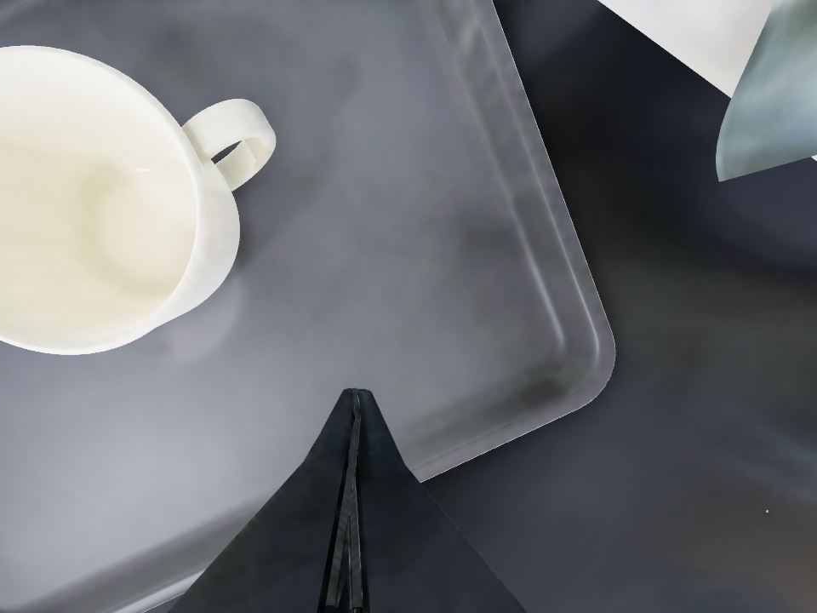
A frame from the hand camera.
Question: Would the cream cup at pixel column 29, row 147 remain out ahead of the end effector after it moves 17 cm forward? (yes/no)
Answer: no

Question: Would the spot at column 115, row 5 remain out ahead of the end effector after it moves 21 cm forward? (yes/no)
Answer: no

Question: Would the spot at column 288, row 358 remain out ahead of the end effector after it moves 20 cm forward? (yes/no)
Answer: no

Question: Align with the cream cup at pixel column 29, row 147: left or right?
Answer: left

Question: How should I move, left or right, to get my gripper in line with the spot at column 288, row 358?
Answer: left

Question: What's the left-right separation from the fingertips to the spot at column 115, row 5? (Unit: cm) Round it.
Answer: left: 10

